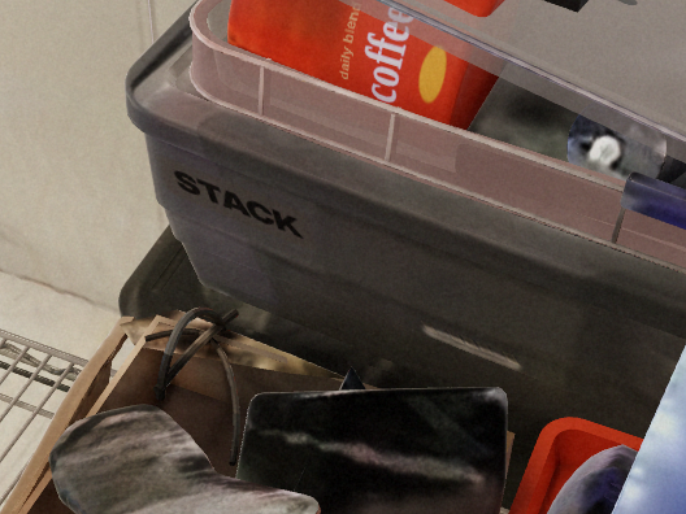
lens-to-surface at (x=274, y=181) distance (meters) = 0.918
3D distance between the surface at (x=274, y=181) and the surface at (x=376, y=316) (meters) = 0.162
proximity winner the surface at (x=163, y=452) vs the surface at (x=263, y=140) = surface at (x=163, y=452)
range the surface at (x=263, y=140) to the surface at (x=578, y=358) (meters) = 0.283
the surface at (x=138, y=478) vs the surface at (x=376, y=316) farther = surface at (x=376, y=316)
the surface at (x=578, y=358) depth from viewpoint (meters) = 0.925
